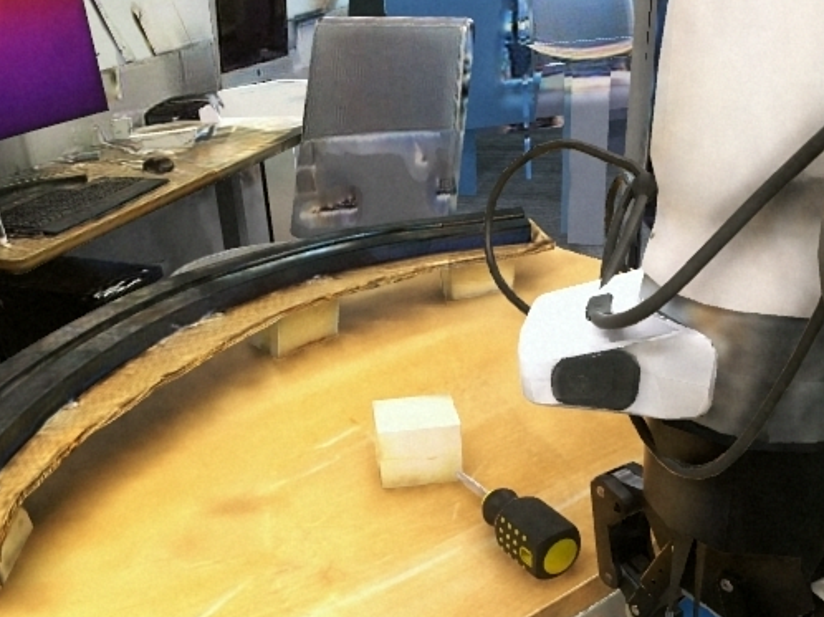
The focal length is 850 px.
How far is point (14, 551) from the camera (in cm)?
52.8
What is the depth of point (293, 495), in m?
0.56
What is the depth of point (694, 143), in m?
0.27
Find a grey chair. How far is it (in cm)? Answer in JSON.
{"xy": [392, 100], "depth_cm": 186.4}
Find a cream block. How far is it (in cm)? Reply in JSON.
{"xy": [416, 427], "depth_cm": 53.6}
